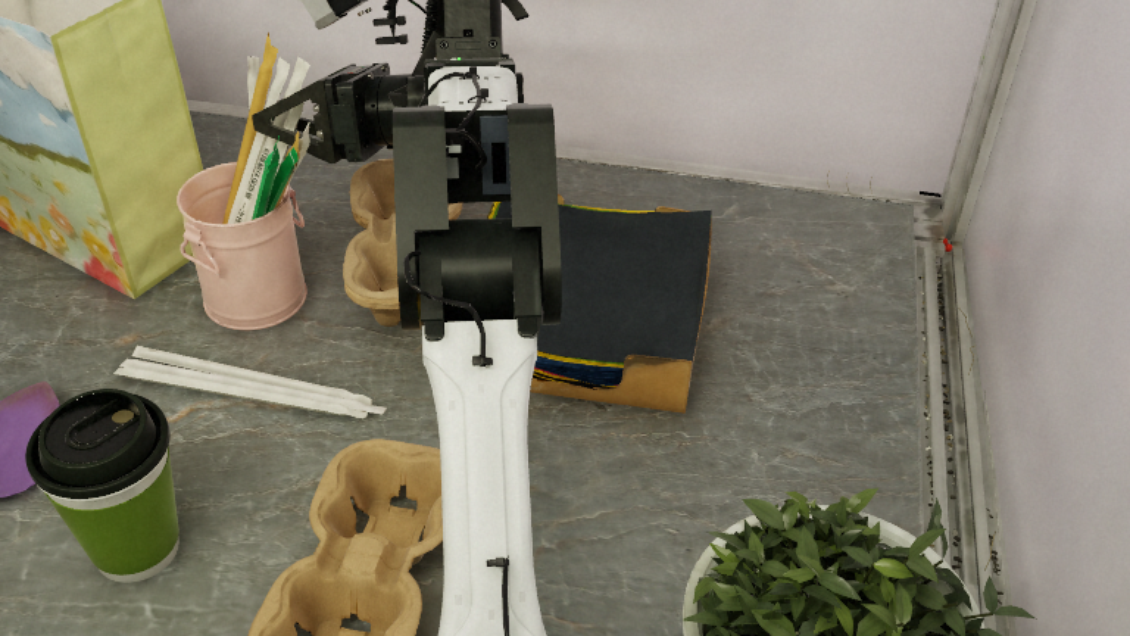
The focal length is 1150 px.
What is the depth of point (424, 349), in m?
0.628
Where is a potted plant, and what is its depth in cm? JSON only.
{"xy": [765, 563], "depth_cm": 61.8}
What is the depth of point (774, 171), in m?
1.242
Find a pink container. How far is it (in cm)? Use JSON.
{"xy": [258, 296], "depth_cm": 100.4}
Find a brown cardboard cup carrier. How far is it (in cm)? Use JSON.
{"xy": [349, 567], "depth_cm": 78.1}
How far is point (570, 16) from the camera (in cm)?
117.6
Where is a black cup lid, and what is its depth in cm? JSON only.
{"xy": [94, 449], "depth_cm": 75.0}
